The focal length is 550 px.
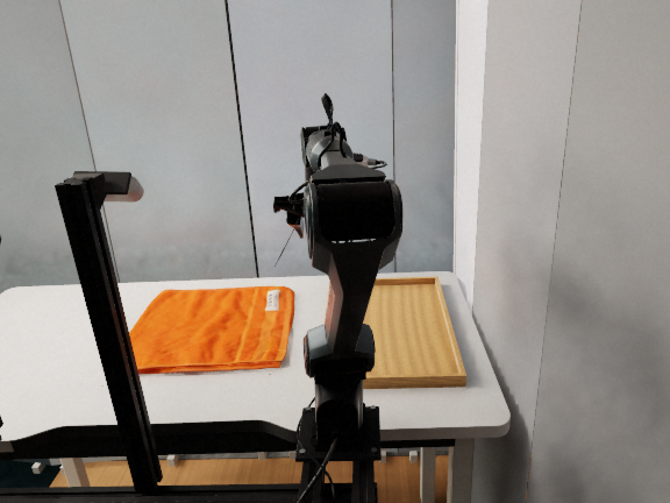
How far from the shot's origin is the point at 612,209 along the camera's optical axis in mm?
627

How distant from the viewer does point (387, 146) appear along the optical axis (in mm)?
1429

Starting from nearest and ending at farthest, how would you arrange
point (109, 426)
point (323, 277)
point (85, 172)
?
point (85, 172) → point (109, 426) → point (323, 277)

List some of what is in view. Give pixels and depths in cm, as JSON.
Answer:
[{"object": "orange towel", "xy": [183, 334], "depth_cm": 119.4}, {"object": "wooden tray wall", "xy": [422, 380], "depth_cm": 99.0}]

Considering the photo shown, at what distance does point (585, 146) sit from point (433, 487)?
1.272 m

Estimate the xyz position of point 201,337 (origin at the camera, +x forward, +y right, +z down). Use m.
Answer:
(1.171, -0.282, 0.181)

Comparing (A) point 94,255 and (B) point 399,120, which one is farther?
(B) point 399,120

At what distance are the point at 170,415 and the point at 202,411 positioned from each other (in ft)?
0.185

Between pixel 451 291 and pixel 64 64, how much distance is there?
1117 mm

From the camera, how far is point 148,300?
1379mm

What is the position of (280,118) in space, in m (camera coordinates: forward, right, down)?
(1.436, -0.141, -0.348)

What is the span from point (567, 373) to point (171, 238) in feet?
3.792

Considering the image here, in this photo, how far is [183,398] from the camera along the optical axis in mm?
1011

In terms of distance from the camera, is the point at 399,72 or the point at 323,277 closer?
the point at 399,72

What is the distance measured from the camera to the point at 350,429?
0.772 m

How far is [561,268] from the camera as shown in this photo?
0.744 meters

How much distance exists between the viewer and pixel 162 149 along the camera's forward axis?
1.478 m

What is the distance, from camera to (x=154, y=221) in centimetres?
155.6
